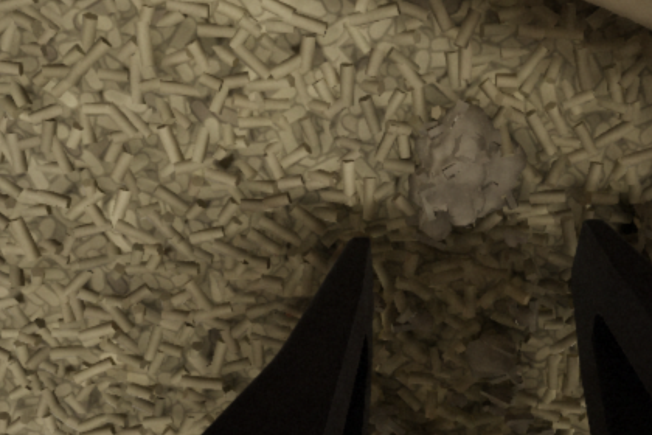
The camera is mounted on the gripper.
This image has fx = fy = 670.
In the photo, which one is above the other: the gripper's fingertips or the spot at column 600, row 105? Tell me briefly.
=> In the photo, the spot at column 600, row 105 is above the gripper's fingertips.
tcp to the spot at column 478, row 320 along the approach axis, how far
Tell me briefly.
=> Roughly 0.3 inches ahead of the tips.
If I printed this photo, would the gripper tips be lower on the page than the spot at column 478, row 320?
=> No.
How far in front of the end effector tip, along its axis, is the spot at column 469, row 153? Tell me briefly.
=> About 0.5 inches, forward only.
